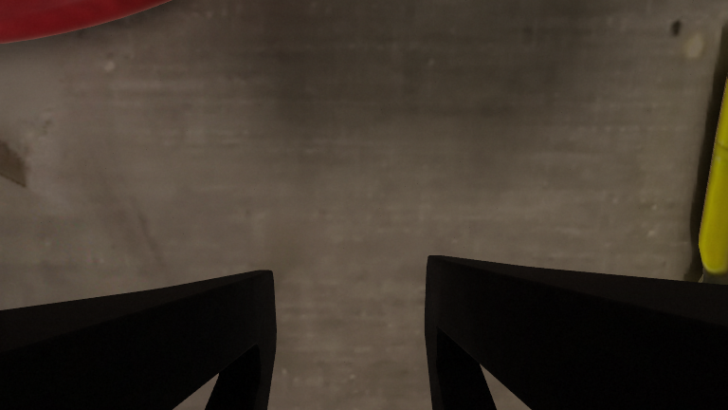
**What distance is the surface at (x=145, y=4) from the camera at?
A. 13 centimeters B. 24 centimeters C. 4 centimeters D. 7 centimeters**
A

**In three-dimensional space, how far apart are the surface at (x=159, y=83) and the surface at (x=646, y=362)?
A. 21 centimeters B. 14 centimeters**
B

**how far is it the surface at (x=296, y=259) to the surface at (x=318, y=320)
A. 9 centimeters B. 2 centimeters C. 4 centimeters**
B

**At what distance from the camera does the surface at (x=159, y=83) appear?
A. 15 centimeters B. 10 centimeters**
A

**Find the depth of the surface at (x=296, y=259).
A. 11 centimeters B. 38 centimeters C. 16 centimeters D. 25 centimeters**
C

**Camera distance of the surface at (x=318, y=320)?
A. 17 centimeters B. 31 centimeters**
A

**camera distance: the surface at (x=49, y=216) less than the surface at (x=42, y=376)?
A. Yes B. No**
B

